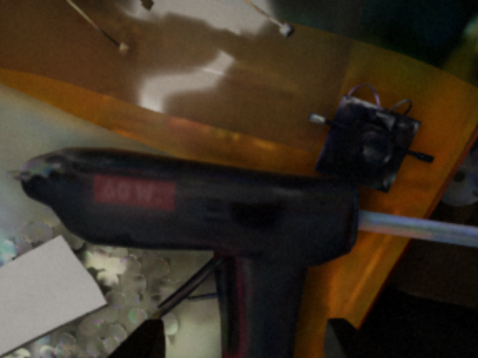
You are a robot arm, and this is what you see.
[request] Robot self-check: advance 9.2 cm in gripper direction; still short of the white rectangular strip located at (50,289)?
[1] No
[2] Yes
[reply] 2
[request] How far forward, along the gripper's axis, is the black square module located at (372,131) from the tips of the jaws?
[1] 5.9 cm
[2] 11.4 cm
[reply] 2
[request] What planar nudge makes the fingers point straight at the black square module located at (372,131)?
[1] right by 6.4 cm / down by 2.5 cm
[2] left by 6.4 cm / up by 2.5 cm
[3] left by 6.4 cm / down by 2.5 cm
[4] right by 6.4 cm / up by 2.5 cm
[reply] 4
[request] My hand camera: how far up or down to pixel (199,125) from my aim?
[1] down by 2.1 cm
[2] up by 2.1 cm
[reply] 2
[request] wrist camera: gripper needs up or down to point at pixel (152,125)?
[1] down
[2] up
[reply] 2
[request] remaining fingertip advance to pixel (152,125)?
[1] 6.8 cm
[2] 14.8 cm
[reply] 2
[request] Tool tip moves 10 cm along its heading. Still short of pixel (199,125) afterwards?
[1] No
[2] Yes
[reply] 2
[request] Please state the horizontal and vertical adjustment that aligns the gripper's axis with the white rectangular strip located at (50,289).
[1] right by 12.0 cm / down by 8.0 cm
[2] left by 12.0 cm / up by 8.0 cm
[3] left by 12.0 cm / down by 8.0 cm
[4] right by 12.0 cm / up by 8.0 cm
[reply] 3
